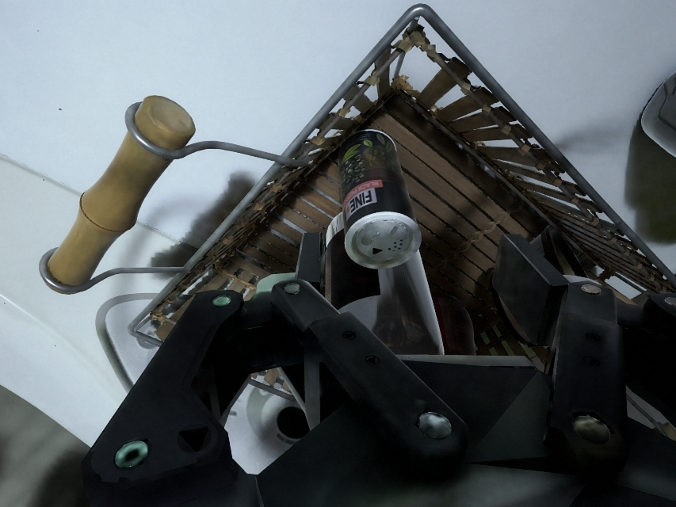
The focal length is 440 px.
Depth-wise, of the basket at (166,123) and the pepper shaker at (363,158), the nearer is the basket.
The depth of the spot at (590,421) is 0.07 m.
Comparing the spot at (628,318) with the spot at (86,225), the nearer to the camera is the spot at (628,318).
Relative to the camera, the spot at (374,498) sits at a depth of 0.07 m.
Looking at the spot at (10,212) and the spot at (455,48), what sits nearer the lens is the spot at (455,48).
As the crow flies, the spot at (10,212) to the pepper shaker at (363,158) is 0.24 m.
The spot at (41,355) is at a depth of 0.30 m.
